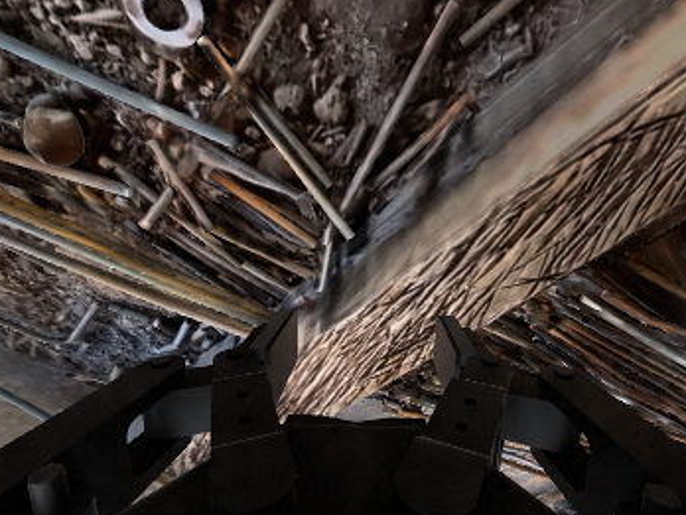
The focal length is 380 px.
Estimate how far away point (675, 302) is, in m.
0.316
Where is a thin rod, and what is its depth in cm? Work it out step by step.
Pixel: (426, 135)
Opposite edges: (370, 188), (474, 92)
Span in the image = sqrt((474 - 370)^2 + (188 - 92)^2) = 142 px
Real span ≈ 8.6 cm
Distance = focal length * real span / span in the image = 380 * 8.6 / 142 = 23.0 cm
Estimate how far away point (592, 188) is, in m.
0.190
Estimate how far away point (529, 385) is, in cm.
10.5
